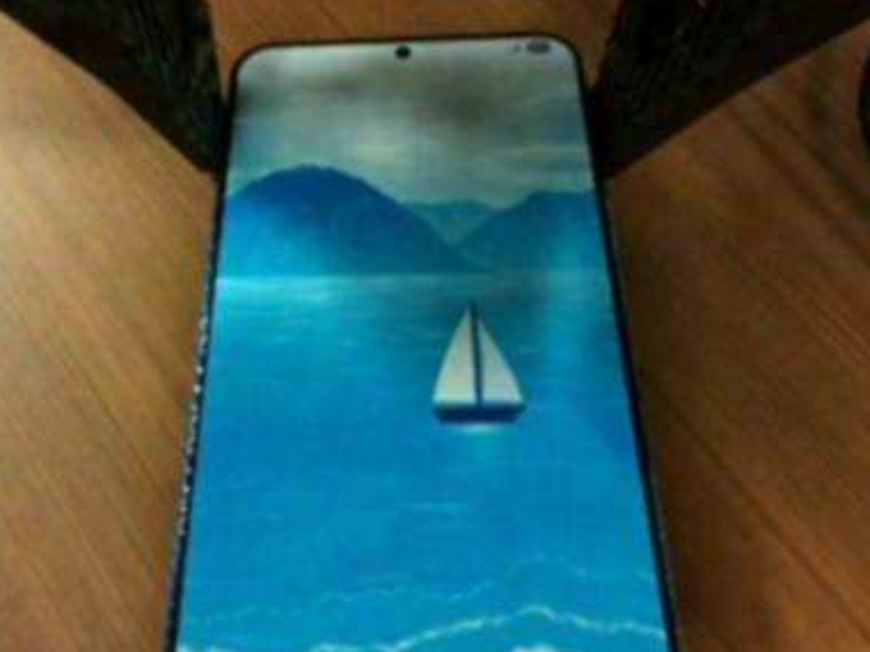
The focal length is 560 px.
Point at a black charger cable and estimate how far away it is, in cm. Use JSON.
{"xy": [868, 97], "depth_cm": 13.6}
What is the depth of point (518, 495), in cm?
8.9
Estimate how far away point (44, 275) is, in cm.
13.9
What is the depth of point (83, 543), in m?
0.123
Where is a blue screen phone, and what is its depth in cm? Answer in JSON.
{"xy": [452, 502], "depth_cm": 8.9}
